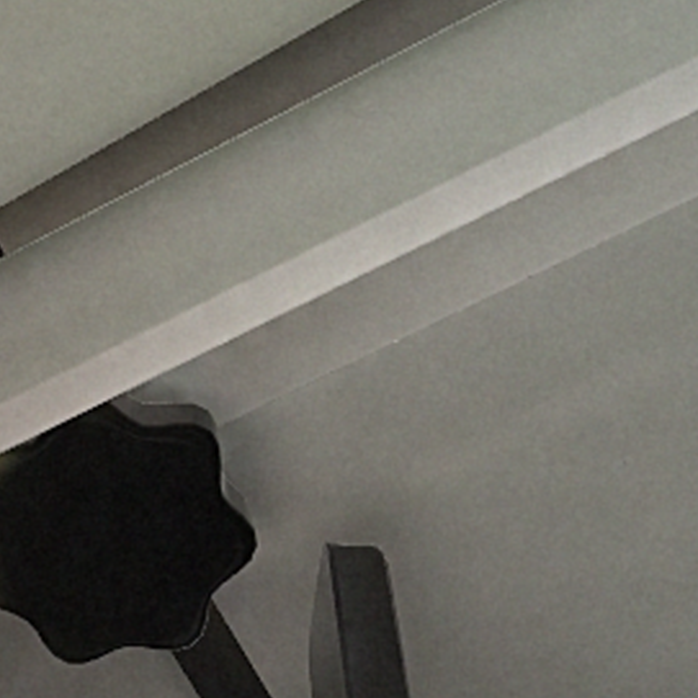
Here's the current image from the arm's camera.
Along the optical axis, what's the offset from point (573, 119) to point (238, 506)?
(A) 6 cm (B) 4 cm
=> (A) 6 cm
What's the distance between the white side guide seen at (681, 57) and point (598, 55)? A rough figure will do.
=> 1 cm
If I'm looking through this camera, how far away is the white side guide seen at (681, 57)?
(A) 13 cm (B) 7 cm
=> (B) 7 cm
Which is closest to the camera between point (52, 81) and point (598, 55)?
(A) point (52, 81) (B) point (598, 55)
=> (B) point (598, 55)
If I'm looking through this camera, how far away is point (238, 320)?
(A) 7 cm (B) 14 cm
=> (A) 7 cm
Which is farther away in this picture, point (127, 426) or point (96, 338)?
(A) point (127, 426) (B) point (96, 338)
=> (A) point (127, 426)
